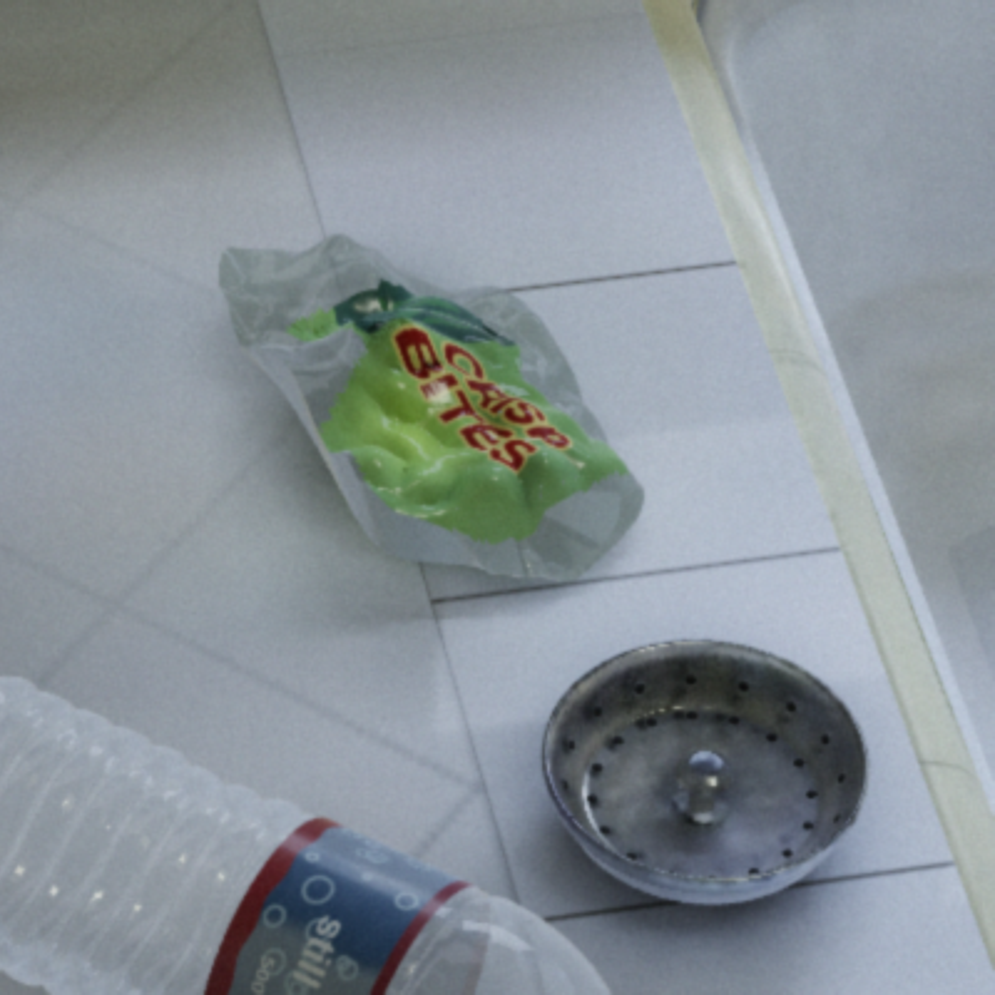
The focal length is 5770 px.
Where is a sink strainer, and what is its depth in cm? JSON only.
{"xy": [660, 720], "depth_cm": 143.6}
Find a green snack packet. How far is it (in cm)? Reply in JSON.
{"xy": [394, 409], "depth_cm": 149.0}
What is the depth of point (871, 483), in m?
1.547
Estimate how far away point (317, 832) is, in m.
1.342
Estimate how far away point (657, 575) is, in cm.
148.9
